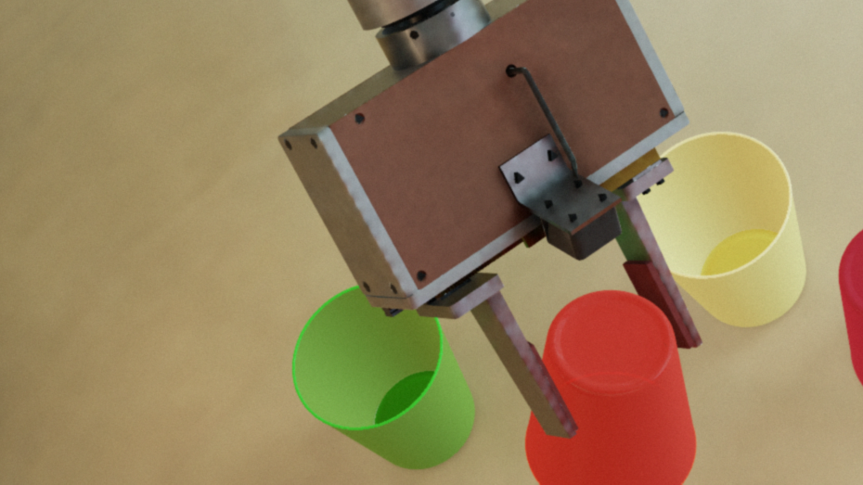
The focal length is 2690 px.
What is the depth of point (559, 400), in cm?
112.9
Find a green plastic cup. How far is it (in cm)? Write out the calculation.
Position in the image: (426, 410)
Edge pixels: (304, 325), (473, 425)
Size in pixels = √((473 - 304)² + (425 - 325)²) = 196 px
Real size ≈ 9.9 cm
Depth = focal length × real size / size in pixels = 2690 × 9.9 / 196 = 135.9 cm
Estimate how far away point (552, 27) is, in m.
1.114
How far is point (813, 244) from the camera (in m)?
1.318
